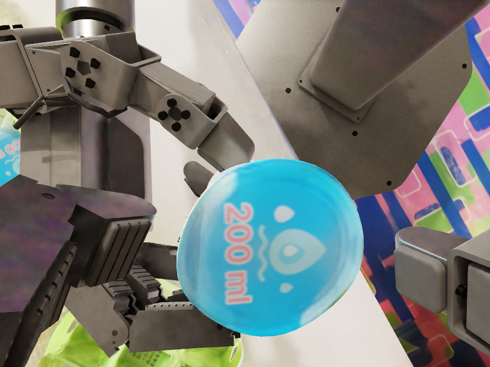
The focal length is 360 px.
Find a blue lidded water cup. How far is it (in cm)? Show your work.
Location: (296, 224)
Edge pixels: (221, 325), (321, 168)
Size in pixels = √((321 - 221)² + (325 - 168)²) = 186 px
Physical size ≈ 7.1 cm
Depth = focal length · physical size / size in pixels = 360 · 7.1 / 186 = 13.7 cm
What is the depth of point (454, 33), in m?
0.835
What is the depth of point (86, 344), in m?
0.450
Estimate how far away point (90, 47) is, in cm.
14.2
